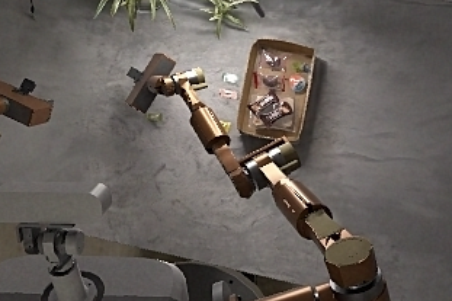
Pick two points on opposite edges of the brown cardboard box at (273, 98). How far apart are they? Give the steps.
Physical span ≈ 26.7 cm
Edge pixels: (266, 137), (284, 41)
Span in the image = sqrt((284 - 266)^2 + (137 - 41)^2) = 98 px
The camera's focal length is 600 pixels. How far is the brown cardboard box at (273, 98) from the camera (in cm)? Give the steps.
Depth = focal length * physical span / span in the image = 600 * 26.7 / 98 = 163.5 cm
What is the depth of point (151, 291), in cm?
86.8
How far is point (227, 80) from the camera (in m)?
1.69
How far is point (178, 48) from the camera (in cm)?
171.4
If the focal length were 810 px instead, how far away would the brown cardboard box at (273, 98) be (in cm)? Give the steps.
Depth = focal length * physical span / span in the image = 810 * 26.7 / 98 = 220.7 cm
